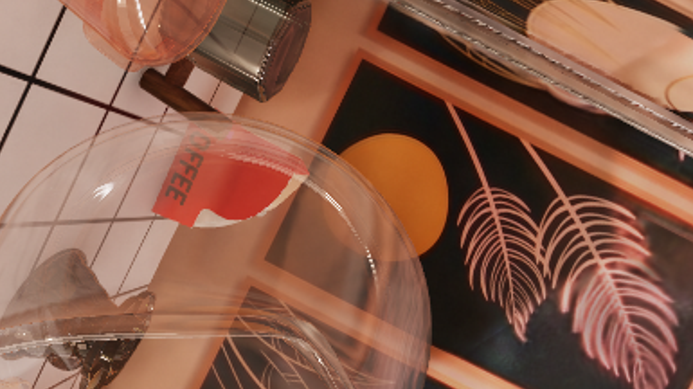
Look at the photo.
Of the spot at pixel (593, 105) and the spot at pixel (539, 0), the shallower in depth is the spot at pixel (539, 0).
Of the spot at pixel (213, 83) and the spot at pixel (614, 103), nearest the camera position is the spot at pixel (213, 83).
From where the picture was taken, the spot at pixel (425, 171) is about 808 mm away.
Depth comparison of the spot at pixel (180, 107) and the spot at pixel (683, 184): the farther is the spot at pixel (683, 184).
